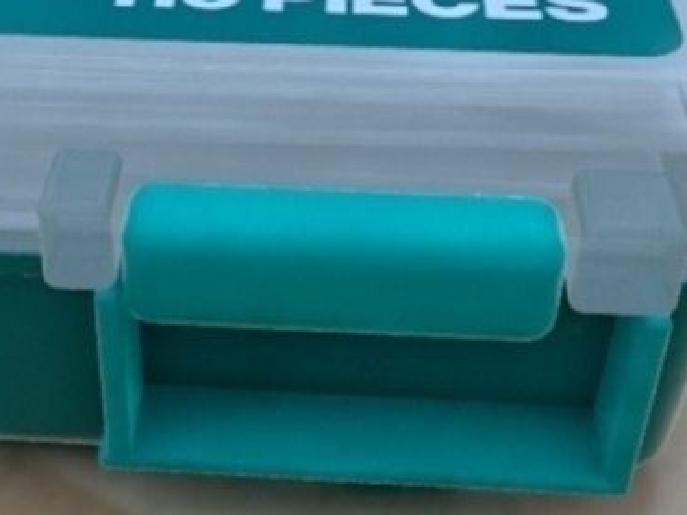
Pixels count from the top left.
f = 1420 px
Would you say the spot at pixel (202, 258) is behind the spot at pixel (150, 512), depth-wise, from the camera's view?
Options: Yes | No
No
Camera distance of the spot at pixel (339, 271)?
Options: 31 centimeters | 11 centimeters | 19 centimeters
11 centimeters
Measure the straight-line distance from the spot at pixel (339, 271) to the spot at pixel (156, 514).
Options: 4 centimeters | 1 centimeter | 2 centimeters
4 centimeters
